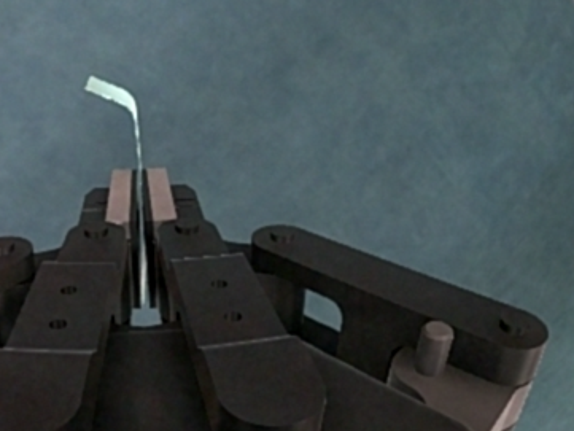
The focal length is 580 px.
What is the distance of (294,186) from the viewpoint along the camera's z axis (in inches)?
10.63

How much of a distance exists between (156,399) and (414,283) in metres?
0.049

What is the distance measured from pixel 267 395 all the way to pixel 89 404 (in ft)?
0.067

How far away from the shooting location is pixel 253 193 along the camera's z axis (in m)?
0.266

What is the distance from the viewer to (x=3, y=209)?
23.9cm

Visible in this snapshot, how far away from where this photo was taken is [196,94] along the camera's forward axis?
241 mm

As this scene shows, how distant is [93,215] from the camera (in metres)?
0.128

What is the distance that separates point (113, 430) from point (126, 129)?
19.3 centimetres

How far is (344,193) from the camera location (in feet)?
0.913

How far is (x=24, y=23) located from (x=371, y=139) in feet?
0.540

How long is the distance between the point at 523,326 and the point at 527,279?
0.276 m

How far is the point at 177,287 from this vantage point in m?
0.086

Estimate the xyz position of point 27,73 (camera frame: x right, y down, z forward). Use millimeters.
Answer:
(-107, -59, 218)

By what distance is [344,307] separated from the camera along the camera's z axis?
3.93 inches

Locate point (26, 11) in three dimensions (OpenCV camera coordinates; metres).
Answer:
(-0.105, -0.083, 0.207)

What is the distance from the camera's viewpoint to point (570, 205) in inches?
12.71

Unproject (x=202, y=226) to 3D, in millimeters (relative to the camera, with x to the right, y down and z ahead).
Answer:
(-17, 2, 115)
